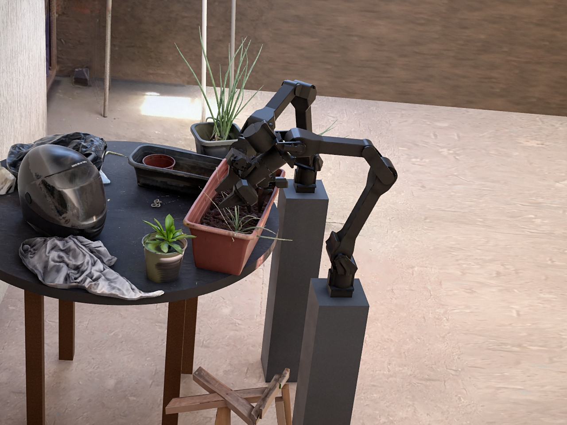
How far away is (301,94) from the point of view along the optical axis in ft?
10.335

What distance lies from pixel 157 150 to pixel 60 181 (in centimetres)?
53.4

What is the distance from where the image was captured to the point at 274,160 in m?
2.684

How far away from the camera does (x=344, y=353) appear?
9.693ft

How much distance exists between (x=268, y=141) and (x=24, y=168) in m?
0.766

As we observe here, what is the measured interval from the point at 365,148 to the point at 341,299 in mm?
447

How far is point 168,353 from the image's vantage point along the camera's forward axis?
318.5cm

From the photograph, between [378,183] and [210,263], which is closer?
[378,183]

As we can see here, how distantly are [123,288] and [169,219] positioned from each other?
230 mm

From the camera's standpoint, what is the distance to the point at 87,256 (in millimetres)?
2856

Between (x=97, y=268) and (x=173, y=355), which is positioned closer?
(x=97, y=268)

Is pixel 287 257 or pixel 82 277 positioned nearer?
pixel 82 277

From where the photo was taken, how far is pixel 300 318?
3634 mm

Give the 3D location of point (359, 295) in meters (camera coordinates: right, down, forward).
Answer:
(0.208, 0.230, 2.928)

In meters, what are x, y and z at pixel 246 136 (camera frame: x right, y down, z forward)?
(-0.092, -0.190, 2.652)

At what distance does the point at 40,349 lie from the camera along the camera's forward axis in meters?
3.206

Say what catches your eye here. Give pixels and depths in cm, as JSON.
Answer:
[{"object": "black motorcycle helmet", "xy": [74, 206], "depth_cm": 293.8}, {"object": "grey crumpled cloth", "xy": [66, 269], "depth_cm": 281.7}, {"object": "green succulent", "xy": [172, 243], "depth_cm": 285.8}]

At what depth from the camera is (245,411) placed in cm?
269.4
